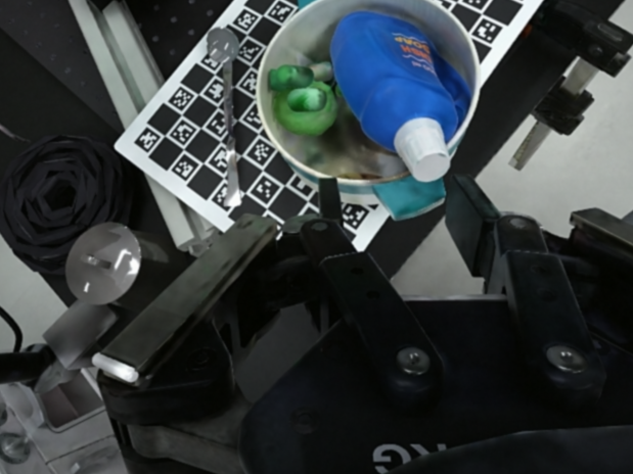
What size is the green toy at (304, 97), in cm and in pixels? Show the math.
Actual size: about 4.5 cm
Endpoints: (300, 65), (309, 135)
Size in the image = sqrt((309 - 300)^2 + (135 - 65)^2) = 71 px
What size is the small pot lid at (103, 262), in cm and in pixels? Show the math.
Actual size: about 5.5 cm
Endpoints: (84, 302), (122, 225)
Size in the image = sqrt((122 - 84)^2 + (302 - 225)^2) = 86 px
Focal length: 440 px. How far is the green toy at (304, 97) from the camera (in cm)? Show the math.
Depth = focal length * actual size / size in the image = 440 * 4.5 / 71 = 27.9 cm
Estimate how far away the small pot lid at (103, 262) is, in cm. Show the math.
Depth = focal length * actual size / size in the image = 440 * 5.5 / 86 = 28.1 cm
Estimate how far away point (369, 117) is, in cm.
22.9
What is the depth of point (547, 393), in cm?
7.3
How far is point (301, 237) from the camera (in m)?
0.125
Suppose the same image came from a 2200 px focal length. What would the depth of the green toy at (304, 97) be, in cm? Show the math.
Depth = focal length * actual size / size in the image = 2200 * 4.5 / 71 = 139.4 cm
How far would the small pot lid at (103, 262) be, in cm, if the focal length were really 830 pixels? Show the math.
Depth = focal length * actual size / size in the image = 830 * 5.5 / 86 = 53.1 cm
